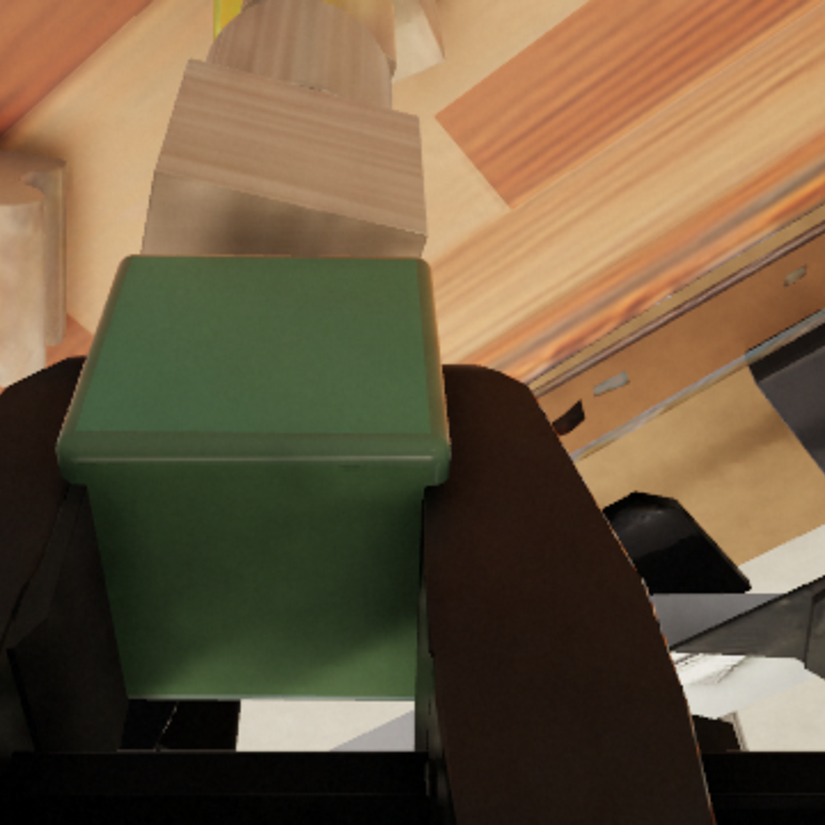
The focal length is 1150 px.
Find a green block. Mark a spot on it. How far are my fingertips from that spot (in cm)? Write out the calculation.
Where the fingertips would meet: pixel (275, 456), depth ≈ 10.8 cm
Green block: pixel (292, 544), depth ≈ 8.8 cm
Ahead = object depth - fingertip depth = 8.8 - 10.8 = -2.0 cm
Right of the fingertips ≈ 0.3 cm
Down from the fingertips ≈ 0.6 cm
Distance = sqrt(ahead^2 + right^2 + down^2) = sqrt((-2.0)^2 + 0.3^2 + 0.6^2) = 2.1 cm
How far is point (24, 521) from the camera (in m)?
0.08
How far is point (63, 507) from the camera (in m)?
0.08
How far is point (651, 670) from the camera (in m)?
0.07
